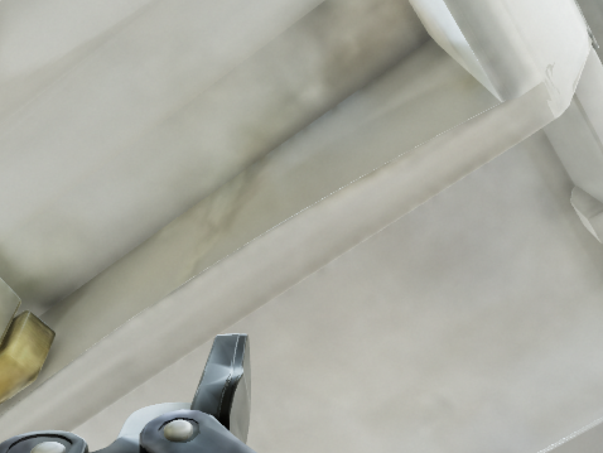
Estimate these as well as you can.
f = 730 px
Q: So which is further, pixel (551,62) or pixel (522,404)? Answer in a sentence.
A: Pixel (522,404) is the farther one.
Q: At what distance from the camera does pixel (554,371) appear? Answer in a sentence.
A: Its depth is about 0.470 m.
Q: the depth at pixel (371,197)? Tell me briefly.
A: Approximately 0.278 m.
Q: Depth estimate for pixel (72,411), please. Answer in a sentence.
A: I'd estimate 0.313 m.
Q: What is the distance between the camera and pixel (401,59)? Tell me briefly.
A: Around 0.371 m.
